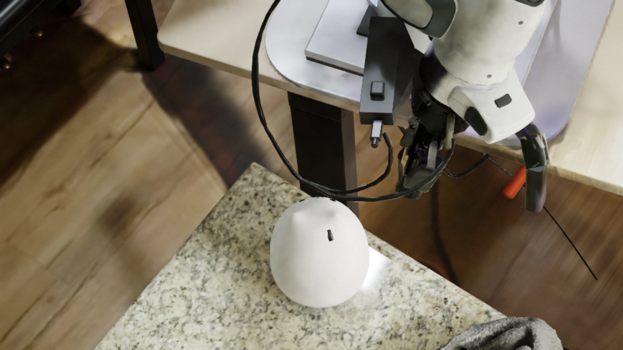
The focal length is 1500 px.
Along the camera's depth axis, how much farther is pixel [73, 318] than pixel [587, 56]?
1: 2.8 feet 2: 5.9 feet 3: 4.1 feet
1

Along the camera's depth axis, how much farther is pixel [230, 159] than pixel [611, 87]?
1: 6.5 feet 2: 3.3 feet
2

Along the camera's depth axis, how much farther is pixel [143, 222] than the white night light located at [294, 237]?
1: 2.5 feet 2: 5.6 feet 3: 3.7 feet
3

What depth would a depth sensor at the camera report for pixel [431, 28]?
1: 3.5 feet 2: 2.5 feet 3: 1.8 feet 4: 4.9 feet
4

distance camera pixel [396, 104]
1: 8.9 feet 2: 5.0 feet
2

